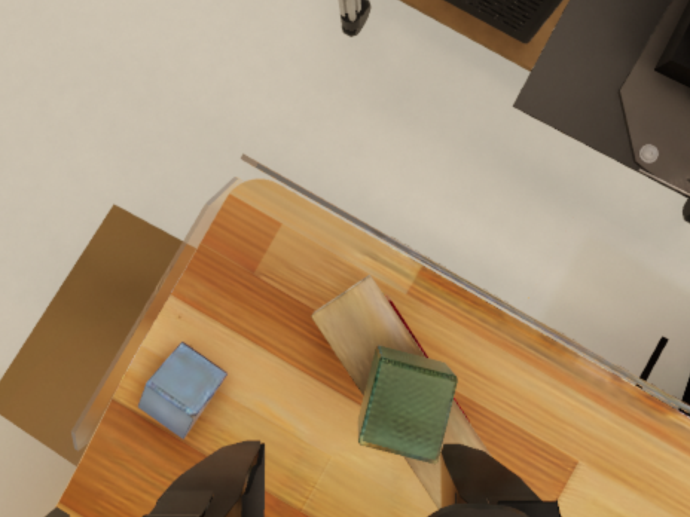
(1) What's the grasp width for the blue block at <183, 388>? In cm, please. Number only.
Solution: 3.0
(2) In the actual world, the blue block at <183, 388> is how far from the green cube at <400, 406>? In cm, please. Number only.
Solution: 13.6
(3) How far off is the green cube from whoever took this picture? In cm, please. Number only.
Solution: 21.2
